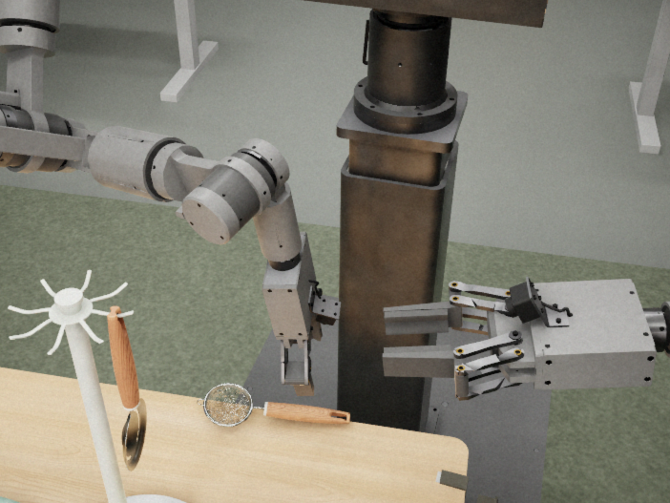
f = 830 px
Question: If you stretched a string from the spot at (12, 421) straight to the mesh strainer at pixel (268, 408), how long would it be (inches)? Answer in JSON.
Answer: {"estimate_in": 14.3}

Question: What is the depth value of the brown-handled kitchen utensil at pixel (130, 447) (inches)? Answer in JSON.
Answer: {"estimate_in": 33.9}

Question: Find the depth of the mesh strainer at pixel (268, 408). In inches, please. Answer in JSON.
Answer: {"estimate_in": 46.2}

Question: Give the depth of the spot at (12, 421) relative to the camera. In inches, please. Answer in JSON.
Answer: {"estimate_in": 46.8}

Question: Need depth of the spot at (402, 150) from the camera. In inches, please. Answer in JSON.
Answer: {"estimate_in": 41.8}

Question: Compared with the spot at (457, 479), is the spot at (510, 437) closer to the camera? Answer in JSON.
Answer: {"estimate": false}

